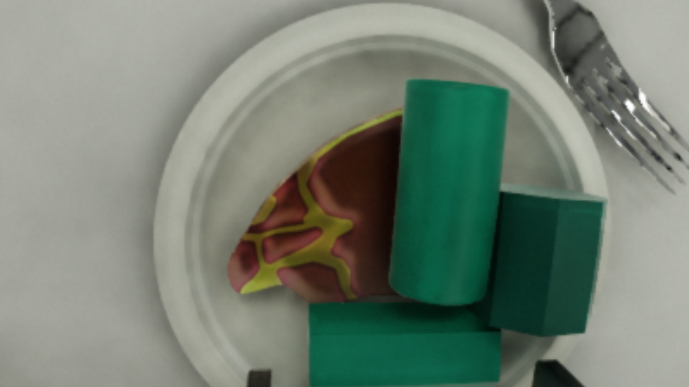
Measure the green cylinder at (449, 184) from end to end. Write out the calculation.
Actual size ≈ 6.0 cm
Endpoints: (439, 303), (458, 81)
Apparent size = √((458 - 439)² + (303 - 81)²) = 223 px
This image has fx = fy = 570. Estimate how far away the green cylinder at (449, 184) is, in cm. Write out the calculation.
Distance = focal length × actual size / apparent size = 570 × 6.0 / 223 = 15.3 cm
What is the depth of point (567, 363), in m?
0.211
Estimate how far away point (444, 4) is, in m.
0.174
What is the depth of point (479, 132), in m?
0.140
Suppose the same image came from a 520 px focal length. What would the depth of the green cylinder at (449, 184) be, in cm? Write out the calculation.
Distance = focal length × actual size / apparent size = 520 × 6.0 / 223 = 14.0 cm
